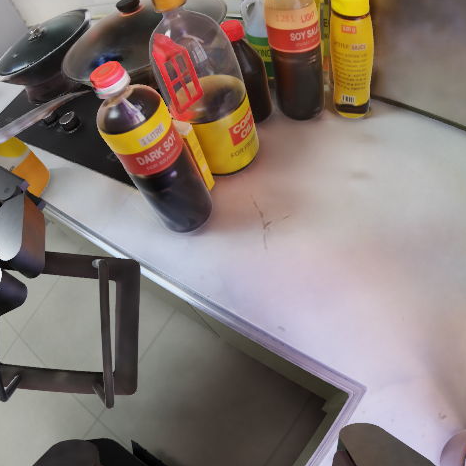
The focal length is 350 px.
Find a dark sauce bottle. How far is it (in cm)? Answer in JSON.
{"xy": [155, 135], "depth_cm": 34.8}
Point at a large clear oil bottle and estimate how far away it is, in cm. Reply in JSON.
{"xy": [225, 118], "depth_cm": 43.2}
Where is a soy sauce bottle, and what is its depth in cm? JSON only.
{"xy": [292, 95], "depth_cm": 49.8}
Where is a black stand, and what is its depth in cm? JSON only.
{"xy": [98, 384], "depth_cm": 27.0}
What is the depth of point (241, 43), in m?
0.454
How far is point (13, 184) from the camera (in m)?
0.239
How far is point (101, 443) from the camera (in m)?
0.903
